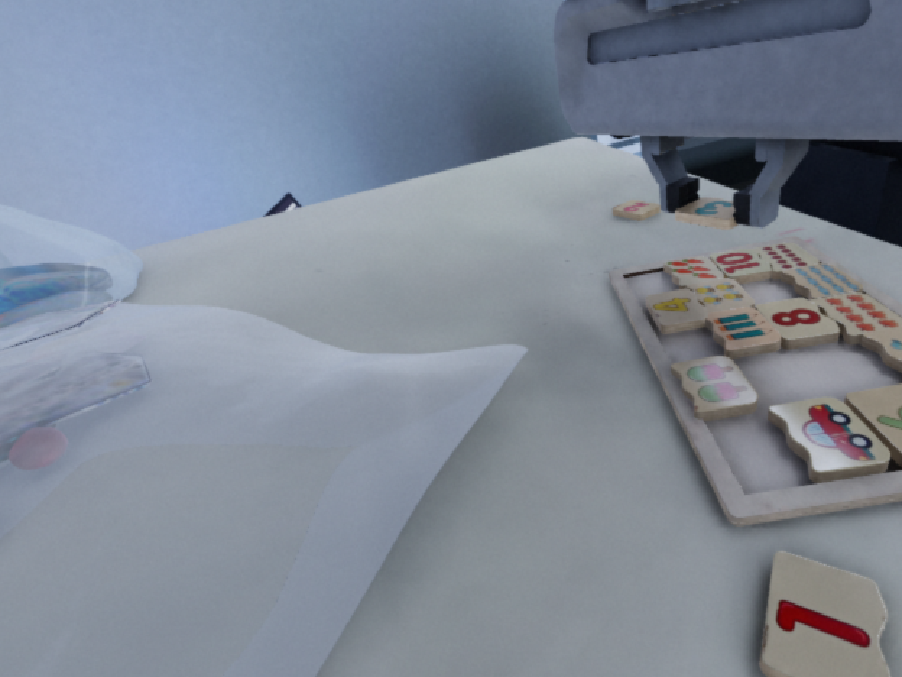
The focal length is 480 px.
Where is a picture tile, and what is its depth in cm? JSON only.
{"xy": [735, 398], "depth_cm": 20.6}
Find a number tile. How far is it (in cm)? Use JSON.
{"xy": [839, 609], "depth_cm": 13.4}
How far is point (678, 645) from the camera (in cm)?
13.9
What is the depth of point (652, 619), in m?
0.147
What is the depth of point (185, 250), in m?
0.621
